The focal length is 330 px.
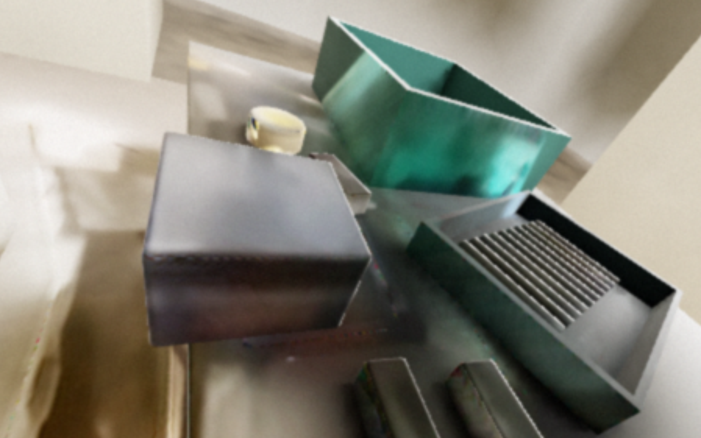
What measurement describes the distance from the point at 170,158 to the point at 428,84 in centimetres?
65.6

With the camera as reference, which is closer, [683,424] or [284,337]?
[284,337]

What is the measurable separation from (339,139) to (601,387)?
0.420 metres

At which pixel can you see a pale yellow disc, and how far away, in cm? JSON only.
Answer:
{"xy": [286, 141], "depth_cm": 40.2}

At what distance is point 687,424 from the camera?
0.843ft

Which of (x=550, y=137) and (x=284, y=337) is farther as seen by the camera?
(x=550, y=137)

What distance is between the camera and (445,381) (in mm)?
220

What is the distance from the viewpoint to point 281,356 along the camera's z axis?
0.667ft

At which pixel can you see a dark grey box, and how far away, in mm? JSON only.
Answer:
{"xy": [209, 237], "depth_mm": 169}

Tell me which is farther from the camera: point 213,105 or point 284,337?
point 213,105

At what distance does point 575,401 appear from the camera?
9.06 inches

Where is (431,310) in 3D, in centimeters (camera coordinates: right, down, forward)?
(6.9, 7.9, 27.5)

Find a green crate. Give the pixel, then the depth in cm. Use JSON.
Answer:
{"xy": [419, 97], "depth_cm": 36.2}

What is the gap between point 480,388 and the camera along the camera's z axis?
0.196 meters

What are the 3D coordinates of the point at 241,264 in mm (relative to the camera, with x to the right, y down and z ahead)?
(-54, 23, 167)

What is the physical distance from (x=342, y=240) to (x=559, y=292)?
263mm

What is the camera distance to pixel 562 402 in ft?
0.777

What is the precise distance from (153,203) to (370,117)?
11.84 inches

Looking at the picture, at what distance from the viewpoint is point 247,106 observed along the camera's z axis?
0.491 m

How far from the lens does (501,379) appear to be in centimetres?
20.7
